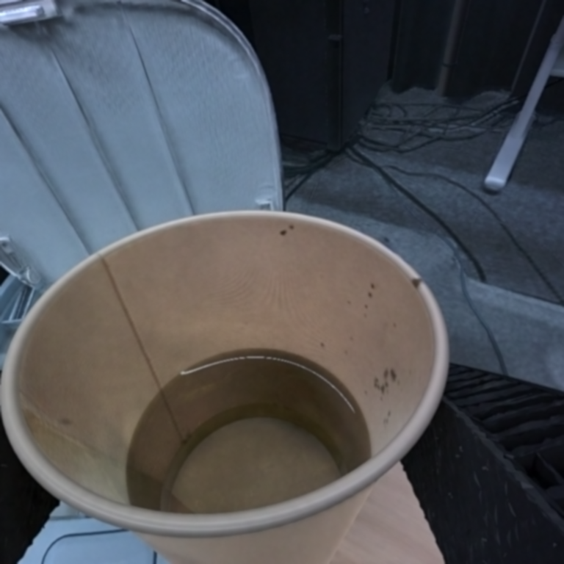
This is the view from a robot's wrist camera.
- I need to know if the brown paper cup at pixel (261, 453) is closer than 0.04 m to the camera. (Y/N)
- N.
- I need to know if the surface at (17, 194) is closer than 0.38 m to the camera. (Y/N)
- Y.
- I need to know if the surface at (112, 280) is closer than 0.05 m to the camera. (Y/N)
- N.
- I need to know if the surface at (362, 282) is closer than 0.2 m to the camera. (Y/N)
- Y.
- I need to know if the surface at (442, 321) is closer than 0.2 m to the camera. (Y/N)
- Y.
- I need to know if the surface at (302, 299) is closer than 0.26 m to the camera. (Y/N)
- Y.
